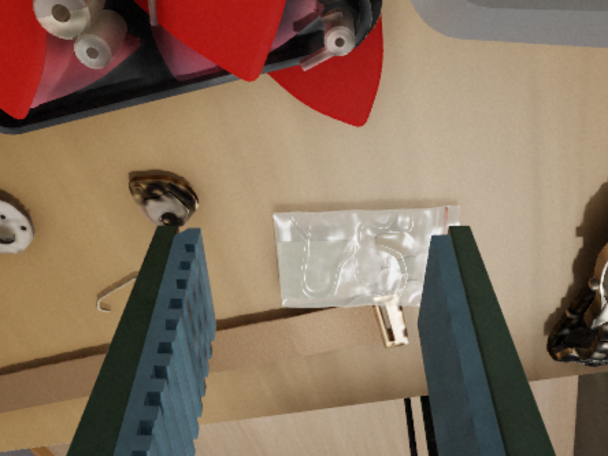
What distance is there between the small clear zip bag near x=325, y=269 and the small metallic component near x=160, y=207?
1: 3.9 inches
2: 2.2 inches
2: 2.2 inches
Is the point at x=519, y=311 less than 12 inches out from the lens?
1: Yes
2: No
1: Yes
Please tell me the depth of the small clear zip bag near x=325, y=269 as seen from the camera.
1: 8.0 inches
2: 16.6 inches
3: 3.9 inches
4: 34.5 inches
1: 8.0 inches
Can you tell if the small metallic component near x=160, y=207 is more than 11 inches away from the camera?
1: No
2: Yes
1: No
